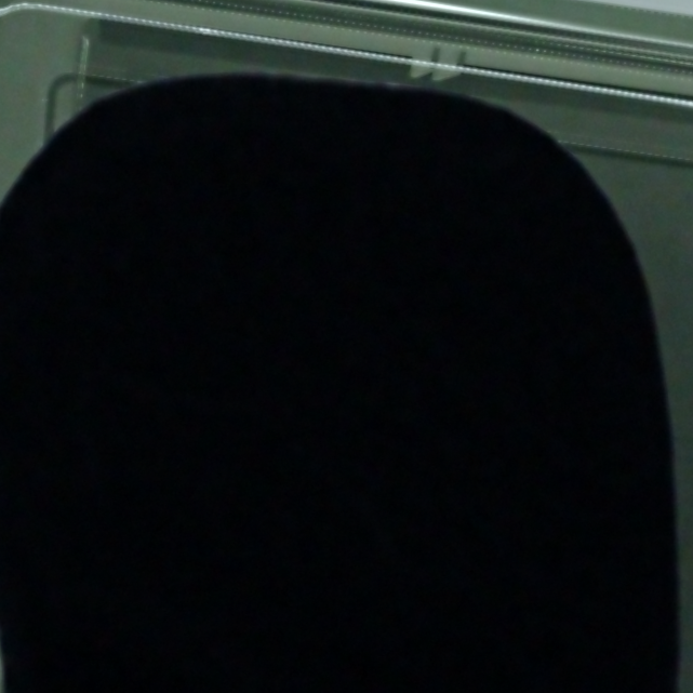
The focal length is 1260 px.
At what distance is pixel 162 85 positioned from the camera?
0.12m

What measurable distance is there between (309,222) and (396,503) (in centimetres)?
2.8

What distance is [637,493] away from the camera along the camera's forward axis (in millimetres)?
124

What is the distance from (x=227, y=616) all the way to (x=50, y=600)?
1.8cm

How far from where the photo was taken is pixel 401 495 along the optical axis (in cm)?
12.0

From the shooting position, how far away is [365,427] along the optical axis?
0.12 meters

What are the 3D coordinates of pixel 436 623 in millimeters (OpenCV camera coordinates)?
(9, 27, 123)

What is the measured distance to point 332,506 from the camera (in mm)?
120

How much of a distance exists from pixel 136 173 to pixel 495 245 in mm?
33

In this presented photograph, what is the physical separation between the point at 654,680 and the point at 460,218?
52 mm

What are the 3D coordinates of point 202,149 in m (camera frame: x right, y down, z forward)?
(-0.013, -0.018, 0.115)

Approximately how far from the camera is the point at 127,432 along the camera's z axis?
4.67 inches

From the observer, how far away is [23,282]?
0.384 feet

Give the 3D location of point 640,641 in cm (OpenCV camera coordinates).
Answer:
(3.0, 3.0, 12.7)

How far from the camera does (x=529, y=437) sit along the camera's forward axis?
12.1cm

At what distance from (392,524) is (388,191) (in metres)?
0.03

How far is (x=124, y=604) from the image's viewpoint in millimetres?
123
